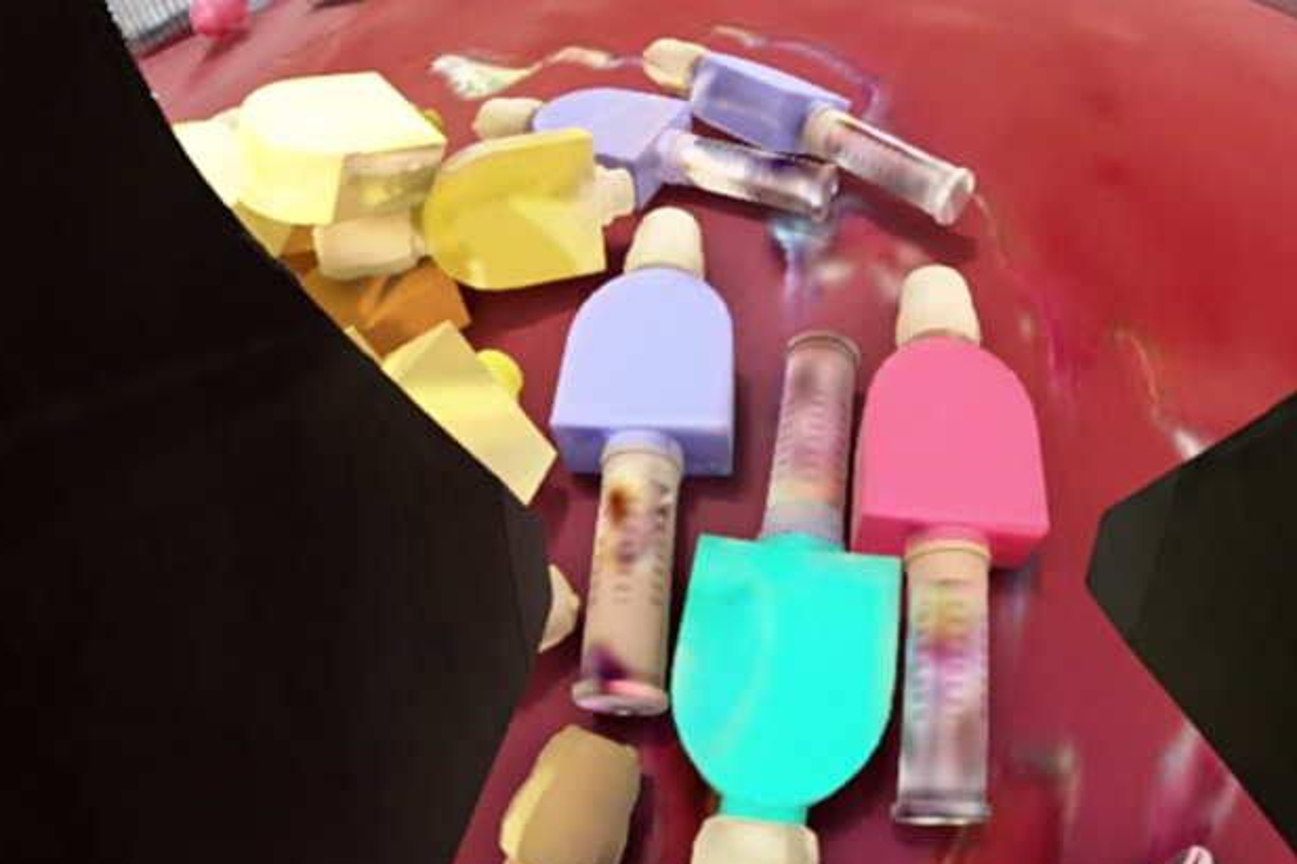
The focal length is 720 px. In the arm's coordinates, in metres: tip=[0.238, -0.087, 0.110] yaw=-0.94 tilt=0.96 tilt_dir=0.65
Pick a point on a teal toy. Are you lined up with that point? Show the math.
Teal toy: pixel (764, 730)
Going straight down, the gripper lands at: (795, 683)
Error right in the image ~ -0.008 m
Error up in the image ~ -0.010 m
Image right, in the arm's axes = (cos(yaw), sin(yaw)) = (cos(-0.94), sin(-0.94)) = (0.590, -0.808)
Image up, in the arm's axes = (-sin(yaw), cos(yaw)) = (0.808, 0.590)
Move = error right * image right + error up * image up = -0.008 * (0.590, -0.808) + (-0.010) * (0.808, 0.590) = (-0.013, 0.001) m
Target = tip + move = (0.238, -0.087) + (-0.013, 0.001) = (0.225, -0.086) m
Length of the move = sqrt((-0.013)**2 + 0.001**2) = 0.013 m
Lined up (within 0.02 m)? 0.013 < 0.02, so yes
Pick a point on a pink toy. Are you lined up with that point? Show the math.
Pink toy: pixel (923, 455)
Going straight down, the gripper lands at: (795, 683)
Error right in the image ~ 0.036 m
Error up in the image ~ 0.059 m
Image right, in the arm's axes = (cos(yaw), sin(yaw)) = (cos(-0.94), sin(-0.94)) = (0.590, -0.808)
Image up, in the arm's axes = (-sin(yaw), cos(yaw)) = (0.808, 0.590)
Move = error right * image right + error up * image up = 0.036 * (0.590, -0.808) + 0.059 * (0.808, 0.590) = (0.069, 0.006) m
Target = tip + move = (0.238, -0.087) + (0.069, 0.006) = (0.307, -0.081) m
Length of the move = sqrt(0.069**2 + 0.006**2) = 0.069 m
Lined up (within 0.02 m)? 0.069 >= 0.02, so no
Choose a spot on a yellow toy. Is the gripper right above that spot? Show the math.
Yellow toy: pixel (516, 192)
Going straight down, the gripper lands at: (795, 683)
Error right in the image ~ -0.087 m
Error up in the image ~ 0.151 m
Image right, in the arm's axes = (cos(yaw), sin(yaw)) = (cos(-0.94), sin(-0.94)) = (0.590, -0.808)
Image up, in the arm's axes = (-sin(yaw), cos(yaw)) = (0.808, 0.590)
Move = error right * image right + error up * image up = -0.087 * (0.590, -0.808) + 0.151 * (0.808, 0.590) = (0.071, 0.159) m
Target = tip + move = (0.238, -0.087) + (0.071, 0.159) = (0.309, 0.072) m
Length of the move = sqrt(0.071**2 + 0.159**2) = 0.174 m
Lined up (within 0.02 m)? 0.174 >= 0.02, so no
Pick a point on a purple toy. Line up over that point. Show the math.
Purple toy: pixel (736, 97)
Going straight down, the gripper lands at: (795, 683)
Error right in the image ~ -0.012 m
Error up in the image ~ 0.224 m
Image right, in the arm's axes = (cos(yaw), sin(yaw)) = (cos(-0.94), sin(-0.94)) = (0.590, -0.808)
Image up, in the arm's axes = (-sin(yaw), cos(yaw)) = (0.808, 0.590)
Move = error right * image right + error up * image up = -0.012 * (0.590, -0.808) + 0.224 * (0.808, 0.590) = (0.174, 0.142) m
Target = tip + move = (0.238, -0.087) + (0.174, 0.142) = (0.412, 0.055) m
Length of the move = sqrt(0.174**2 + 0.142**2) = 0.225 m
Lined up before moving (within 0.02 m)? 0.225 >= 0.02, so no
